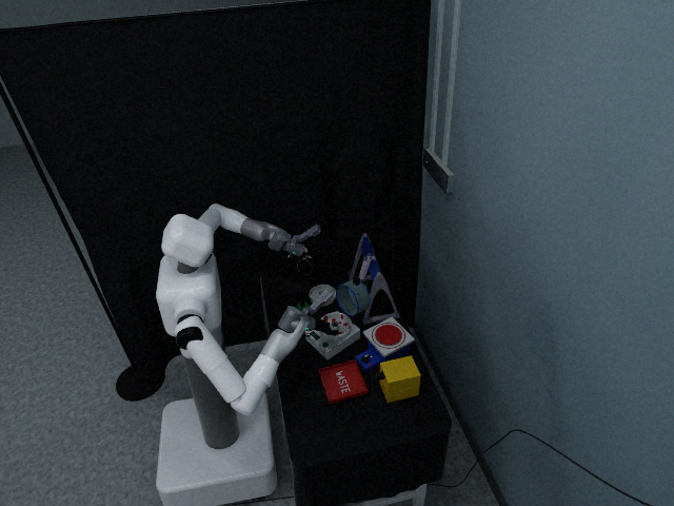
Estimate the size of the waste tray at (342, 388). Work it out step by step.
True span ≈ 16.0 cm
Edge pixels: (323, 386), (362, 376)
Span in the image = sqrt((362 - 323)^2 + (386 - 376)^2) = 40 px
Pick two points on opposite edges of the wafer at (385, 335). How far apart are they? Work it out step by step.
True span ≈ 11.0 cm
Edge pixels: (374, 335), (402, 335)
Span in the image = 402 - 374 = 28 px
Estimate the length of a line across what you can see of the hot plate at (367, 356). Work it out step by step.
True span ≈ 23.9 cm
Edge pixels: (355, 358), (407, 332)
Span in the image = sqrt((407 - 355)^2 + (358 - 332)^2) = 58 px
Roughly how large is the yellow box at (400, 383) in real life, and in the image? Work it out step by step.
True span ≈ 15.2 cm
Edge pixels: (394, 359), (404, 398)
Span in the image = sqrt((404 - 394)^2 + (398 - 359)^2) = 40 px
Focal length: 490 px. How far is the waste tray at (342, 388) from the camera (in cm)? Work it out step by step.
Distance from the camera = focal length * true span / span in the image = 490 * 16.0 / 40 = 196.0 cm
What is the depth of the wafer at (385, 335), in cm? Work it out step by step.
Distance from the camera = focal length * true span / span in the image = 490 * 11.0 / 28 = 192.5 cm
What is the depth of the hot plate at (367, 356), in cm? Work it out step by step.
Distance from the camera = focal length * true span / span in the image = 490 * 23.9 / 58 = 201.9 cm
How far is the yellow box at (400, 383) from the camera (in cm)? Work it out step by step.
Distance from the camera = focal length * true span / span in the image = 490 * 15.2 / 40 = 186.2 cm
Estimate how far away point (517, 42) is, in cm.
141.9
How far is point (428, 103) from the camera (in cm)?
216.8
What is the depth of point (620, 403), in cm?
128.4
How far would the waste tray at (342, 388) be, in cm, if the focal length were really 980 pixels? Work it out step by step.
Distance from the camera = focal length * true span / span in the image = 980 * 16.0 / 40 = 392.0 cm
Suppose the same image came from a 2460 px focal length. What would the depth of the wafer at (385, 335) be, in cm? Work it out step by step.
Distance from the camera = focal length * true span / span in the image = 2460 * 11.0 / 28 = 966.4 cm
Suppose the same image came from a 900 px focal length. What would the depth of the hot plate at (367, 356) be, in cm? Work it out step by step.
Distance from the camera = focal length * true span / span in the image = 900 * 23.9 / 58 = 370.9 cm
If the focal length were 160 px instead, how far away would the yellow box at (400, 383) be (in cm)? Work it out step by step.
Distance from the camera = focal length * true span / span in the image = 160 * 15.2 / 40 = 60.8 cm
